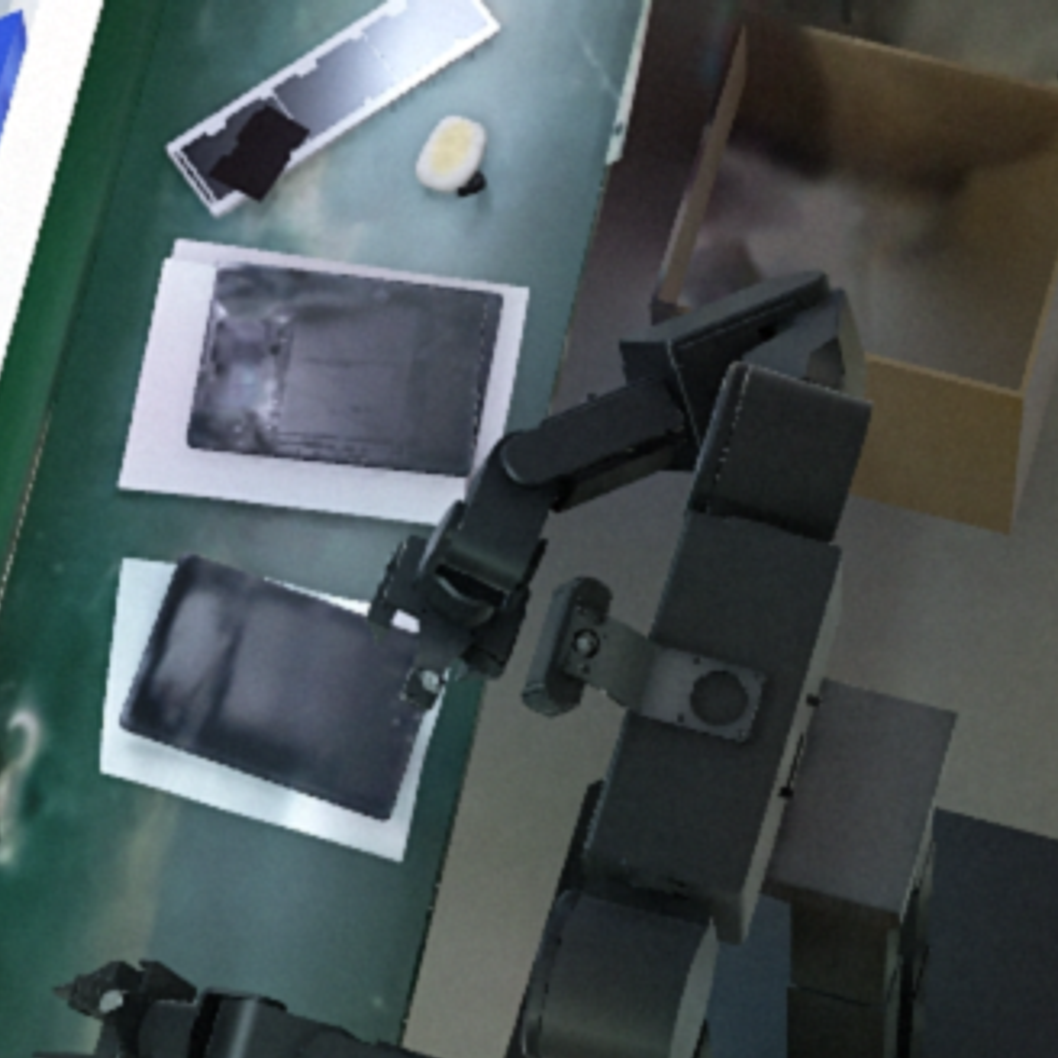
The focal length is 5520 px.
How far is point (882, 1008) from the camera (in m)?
4.057
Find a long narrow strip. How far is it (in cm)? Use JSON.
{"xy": [317, 88], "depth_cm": 448.1}
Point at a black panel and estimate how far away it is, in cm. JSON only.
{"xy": [379, 343], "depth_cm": 438.9}
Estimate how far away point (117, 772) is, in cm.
427.7
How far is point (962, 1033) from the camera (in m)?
4.686
